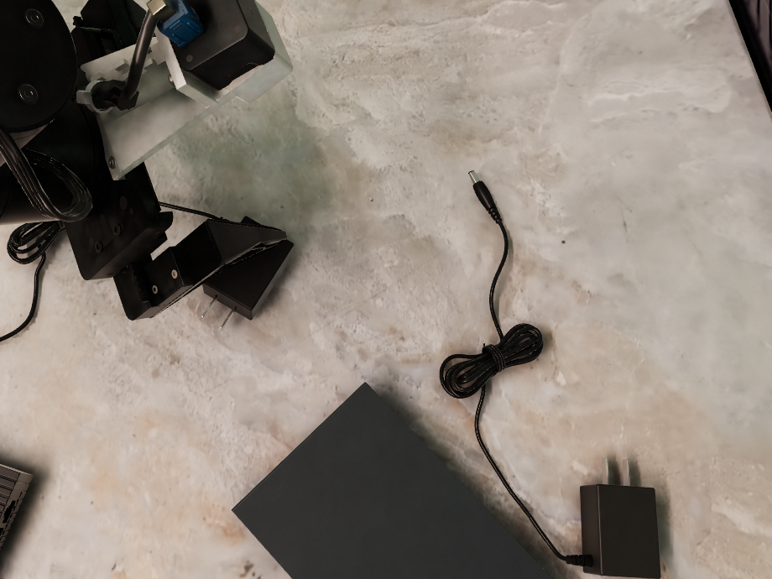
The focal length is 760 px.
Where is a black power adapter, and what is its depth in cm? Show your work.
Pixel: (621, 534)
Endpoints: (580, 515), (656, 519)
Apparent size = √((656 - 580)² + (519 - 515)²) = 76 px
Physical size ≈ 4.1 cm
Distance from the camera = focal length · physical size / apparent size = 760 · 4.1 / 76 = 41.0 cm
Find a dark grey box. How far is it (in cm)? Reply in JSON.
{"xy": [435, 563], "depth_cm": 40.4}
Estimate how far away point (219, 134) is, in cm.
49.6
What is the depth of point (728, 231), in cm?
51.8
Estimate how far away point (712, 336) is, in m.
0.493
